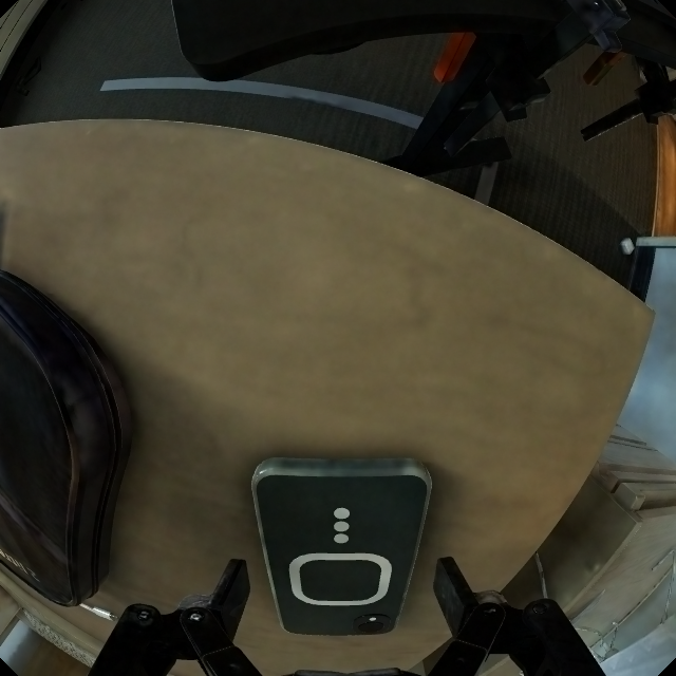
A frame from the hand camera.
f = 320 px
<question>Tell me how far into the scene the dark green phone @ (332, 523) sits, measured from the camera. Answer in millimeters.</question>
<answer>119 mm</answer>
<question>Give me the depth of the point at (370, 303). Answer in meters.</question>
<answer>0.112 m</answer>
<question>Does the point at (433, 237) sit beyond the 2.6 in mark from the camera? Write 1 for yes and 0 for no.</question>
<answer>1</answer>
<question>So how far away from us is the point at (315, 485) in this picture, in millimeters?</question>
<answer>115 mm</answer>
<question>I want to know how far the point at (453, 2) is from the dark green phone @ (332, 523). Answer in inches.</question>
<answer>9.8 in</answer>
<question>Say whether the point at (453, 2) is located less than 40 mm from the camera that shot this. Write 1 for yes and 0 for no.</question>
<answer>0</answer>
